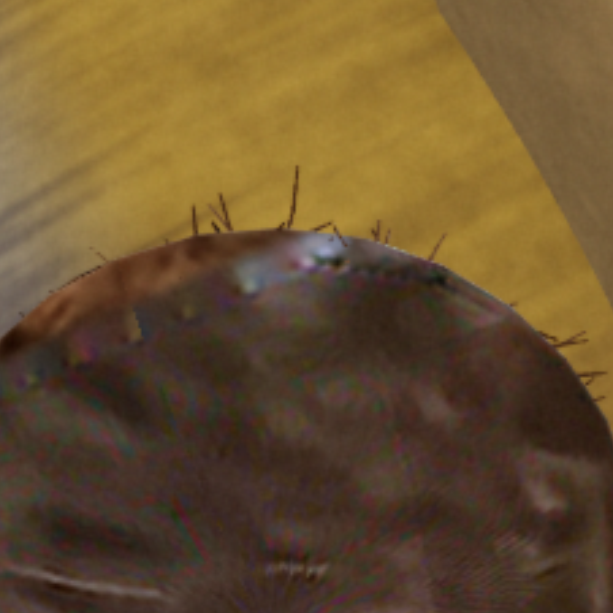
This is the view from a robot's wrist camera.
Q1. Now determine: the point at <221, 478> or the point at <489, 82>, which is farther from the camera?
A1. The point at <489, 82>

Q2. The point at <576, 123> is how far from the camera? Round it.
A2. 0.16 m

Q3. the depth at the point at <606, 226>? Round it.
A3. 0.17 m

Q4. Compute the depth of the point at <454, 318> in camera coordinates. Round it.
A4. 0.07 m

Q5. What's the z-distance of the point at <90, 489> from the camera? Round it.
A5. 0.06 m

